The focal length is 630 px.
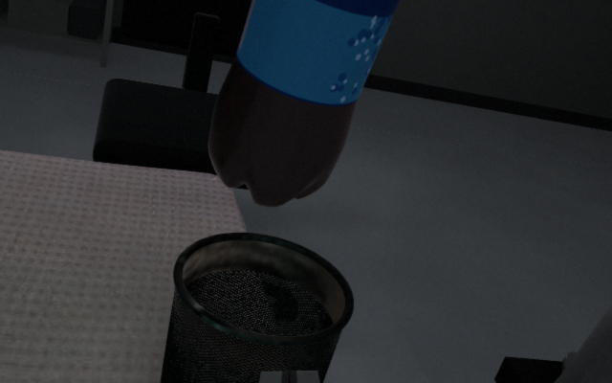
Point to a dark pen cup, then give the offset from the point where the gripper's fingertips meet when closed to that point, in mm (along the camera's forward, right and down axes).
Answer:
(182,364), offset (148, -54, 27)

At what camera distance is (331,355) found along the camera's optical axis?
304 mm

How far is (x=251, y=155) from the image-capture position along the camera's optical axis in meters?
0.241

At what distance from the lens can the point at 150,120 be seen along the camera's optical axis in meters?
1.354

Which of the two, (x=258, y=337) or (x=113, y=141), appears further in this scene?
(x=113, y=141)

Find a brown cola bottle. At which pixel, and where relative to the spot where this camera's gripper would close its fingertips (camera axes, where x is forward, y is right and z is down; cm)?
[311,111], offset (8.8, 0.6, -8.3)

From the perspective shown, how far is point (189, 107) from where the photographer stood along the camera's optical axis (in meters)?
1.481

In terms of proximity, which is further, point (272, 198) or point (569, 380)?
point (569, 380)

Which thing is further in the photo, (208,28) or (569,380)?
(208,28)

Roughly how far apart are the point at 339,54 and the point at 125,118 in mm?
1182

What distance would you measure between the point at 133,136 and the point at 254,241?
0.976m

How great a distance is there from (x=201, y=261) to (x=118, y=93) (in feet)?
3.981

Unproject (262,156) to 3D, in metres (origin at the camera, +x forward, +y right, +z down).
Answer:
(0.240, -0.017, -0.013)

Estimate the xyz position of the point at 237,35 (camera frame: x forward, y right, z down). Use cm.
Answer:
(159.0, -17.3, -39.4)

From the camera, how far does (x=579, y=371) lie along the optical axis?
377 mm

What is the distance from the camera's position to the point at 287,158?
240 millimetres

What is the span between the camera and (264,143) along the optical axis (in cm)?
23.7

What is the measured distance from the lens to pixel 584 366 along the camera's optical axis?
37.3cm

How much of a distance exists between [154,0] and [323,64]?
4.594 ft
